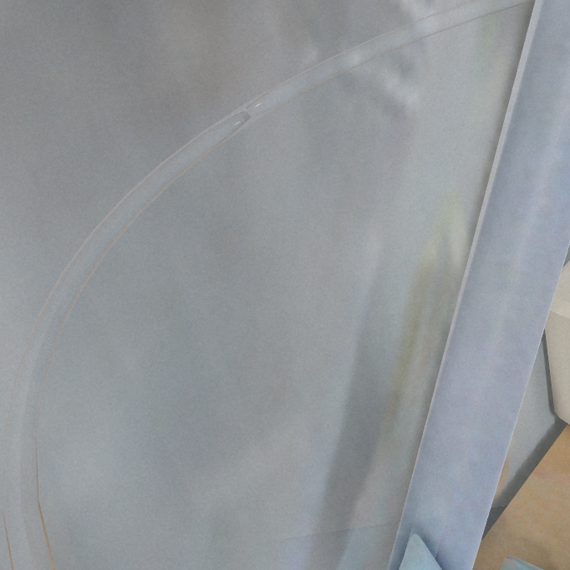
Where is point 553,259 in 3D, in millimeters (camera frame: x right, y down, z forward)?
(33, -3, 93)

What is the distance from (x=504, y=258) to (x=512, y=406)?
0.063ft

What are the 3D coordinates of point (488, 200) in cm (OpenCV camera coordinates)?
(2.6, -1.1, 9.8)

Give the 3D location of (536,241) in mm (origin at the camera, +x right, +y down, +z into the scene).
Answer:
(30, -5, 92)

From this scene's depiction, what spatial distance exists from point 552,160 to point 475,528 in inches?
1.89

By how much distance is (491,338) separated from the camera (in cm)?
9.4

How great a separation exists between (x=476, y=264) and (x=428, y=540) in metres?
0.037

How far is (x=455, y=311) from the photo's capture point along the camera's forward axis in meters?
0.104

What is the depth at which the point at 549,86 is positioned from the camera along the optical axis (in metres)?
0.091

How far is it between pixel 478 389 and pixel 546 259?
1.8 centimetres

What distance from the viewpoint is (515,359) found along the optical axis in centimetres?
9.4

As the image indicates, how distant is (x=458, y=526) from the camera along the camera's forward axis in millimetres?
96

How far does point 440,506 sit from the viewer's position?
0.096 metres

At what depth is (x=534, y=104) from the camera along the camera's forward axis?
0.092 meters

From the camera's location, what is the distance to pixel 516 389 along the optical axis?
0.310 ft

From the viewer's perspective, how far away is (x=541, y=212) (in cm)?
9.2
